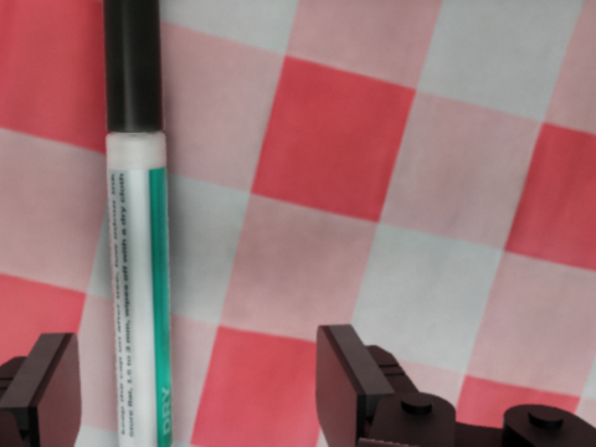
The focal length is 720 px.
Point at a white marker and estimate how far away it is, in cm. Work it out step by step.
Location: (153, 374)
Edges: (111, 290), (170, 288)
Apparent size = √((170 - 111)² + (290 - 288)²) = 59 px
Real size ≈ 1.6 cm
Depth = focal length · real size / apparent size = 720 · 1.6 / 59 = 19.5 cm
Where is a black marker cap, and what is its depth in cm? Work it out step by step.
Location: (133, 90)
Edges: (104, 67), (162, 65)
Apparent size = √((162 - 104)² + (67 - 65)²) = 58 px
Real size ≈ 1.5 cm
Depth = focal length · real size / apparent size = 720 · 1.5 / 58 = 18.6 cm
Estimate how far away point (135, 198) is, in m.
0.194
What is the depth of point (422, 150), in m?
0.214
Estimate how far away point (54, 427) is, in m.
0.129
